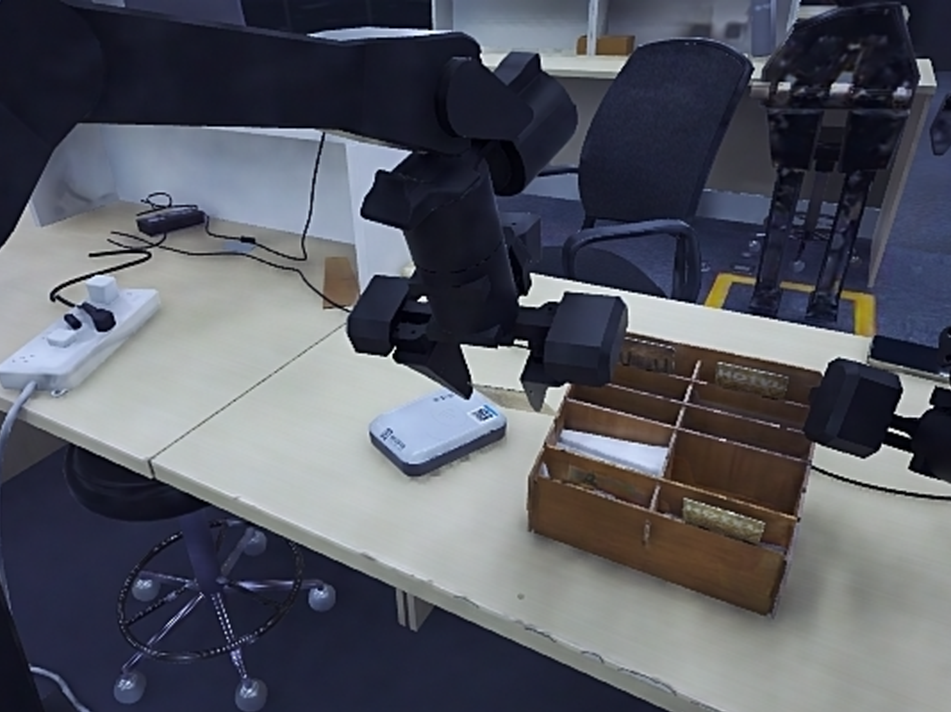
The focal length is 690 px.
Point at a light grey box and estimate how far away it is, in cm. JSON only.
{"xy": [438, 420], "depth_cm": 71.5}
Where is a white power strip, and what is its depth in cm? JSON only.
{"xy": [93, 332], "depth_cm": 90.4}
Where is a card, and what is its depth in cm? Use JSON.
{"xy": [628, 352], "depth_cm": 61.2}
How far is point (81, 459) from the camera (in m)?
1.096
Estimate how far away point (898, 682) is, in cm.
47.6
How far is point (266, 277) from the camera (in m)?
1.109
